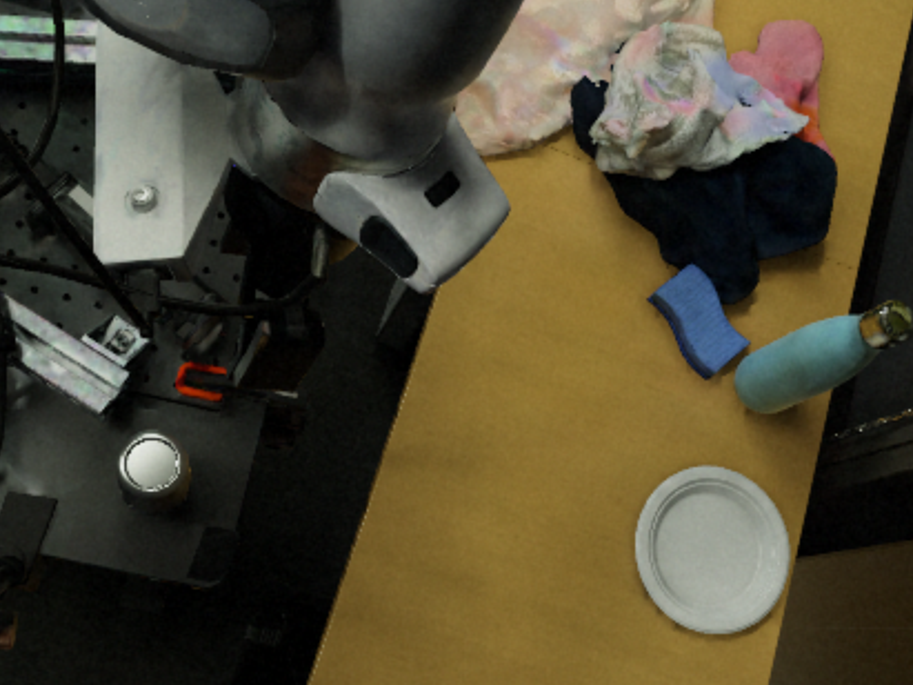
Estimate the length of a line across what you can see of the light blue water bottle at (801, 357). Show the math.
True span ≈ 6.6 cm
Edges: (789, 333), (819, 393)
Span in pixels = √((819 − 789)² + (393 − 333)²) = 67 px
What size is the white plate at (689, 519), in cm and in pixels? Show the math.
True span ≈ 17.3 cm
Edges: (713, 467), (713, 633)
Span in pixels = 633 − 467 = 166 px
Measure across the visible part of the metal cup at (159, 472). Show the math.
True span ≈ 5.4 cm
Edges: (115, 472), (190, 472)
Span in pixels = 190 − 115 = 75 px
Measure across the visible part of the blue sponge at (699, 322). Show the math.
True span ≈ 10.9 cm
Edges: (670, 278), (726, 363)
Span in pixels = √((726 − 670)² + (363 − 278)²) = 102 px
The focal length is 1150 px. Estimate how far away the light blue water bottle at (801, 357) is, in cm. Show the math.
Distance = focal length × true span ÷ span in pixels = 1150 × 6.6 ÷ 67 = 113.3 cm
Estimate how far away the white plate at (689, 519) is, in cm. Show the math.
Distance = focal length × true span ÷ span in pixels = 1150 × 17.3 ÷ 166 = 119.8 cm
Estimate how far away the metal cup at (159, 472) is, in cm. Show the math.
Distance = focal length × true span ÷ span in pixels = 1150 × 5.4 ÷ 75 = 82.8 cm
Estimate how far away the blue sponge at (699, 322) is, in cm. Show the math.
Distance = focal length × true span ÷ span in pixels = 1150 × 10.9 ÷ 102 = 122.9 cm
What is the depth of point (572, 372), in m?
1.221
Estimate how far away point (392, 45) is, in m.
0.418
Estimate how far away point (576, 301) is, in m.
1.240
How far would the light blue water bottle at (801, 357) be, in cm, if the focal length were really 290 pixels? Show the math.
Distance = focal length × true span ÷ span in pixels = 290 × 6.6 ÷ 67 = 28.6 cm
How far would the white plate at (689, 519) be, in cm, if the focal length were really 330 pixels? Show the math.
Distance = focal length × true span ÷ span in pixels = 330 × 17.3 ÷ 166 = 34.4 cm
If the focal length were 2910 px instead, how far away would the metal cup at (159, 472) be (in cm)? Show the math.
Distance = focal length × true span ÷ span in pixels = 2910 × 5.4 ÷ 75 = 209.5 cm
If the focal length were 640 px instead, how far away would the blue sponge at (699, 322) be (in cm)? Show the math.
Distance = focal length × true span ÷ span in pixels = 640 × 10.9 ÷ 102 = 68.4 cm
